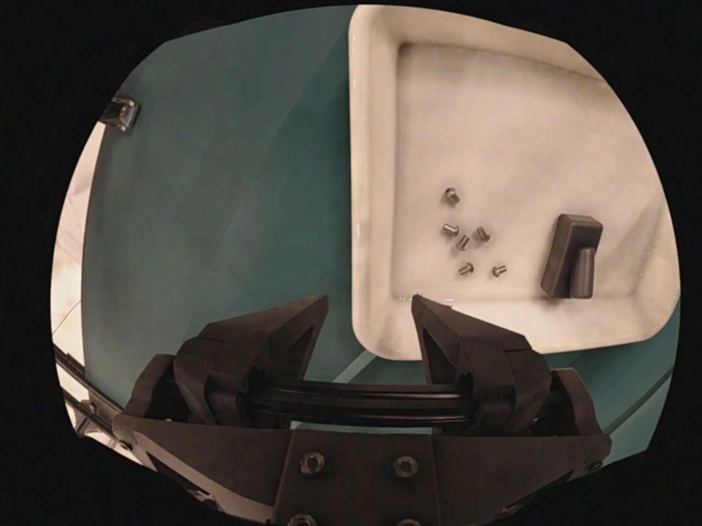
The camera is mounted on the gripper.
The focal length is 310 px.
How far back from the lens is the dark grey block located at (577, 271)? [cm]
17.3 cm

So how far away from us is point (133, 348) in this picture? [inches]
11.2 in

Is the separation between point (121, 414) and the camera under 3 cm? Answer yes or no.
no

